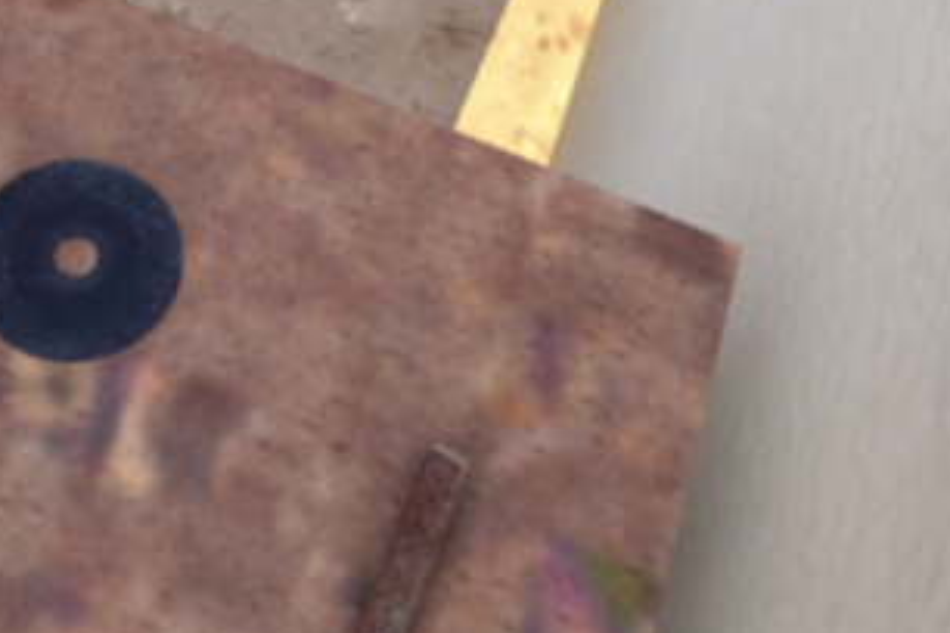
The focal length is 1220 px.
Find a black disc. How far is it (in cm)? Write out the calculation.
Position in the image: (66, 187)
Opposite edges: (74, 159), (74, 363)
Size in the image = 363 - 159 = 204 px
True size ≈ 11.1 cm
Depth = focal length × true size / size in the image = 1220 × 11.1 / 204 = 66.4 cm
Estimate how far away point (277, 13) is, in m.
1.693
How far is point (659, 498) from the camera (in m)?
0.632
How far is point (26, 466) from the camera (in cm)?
59.3
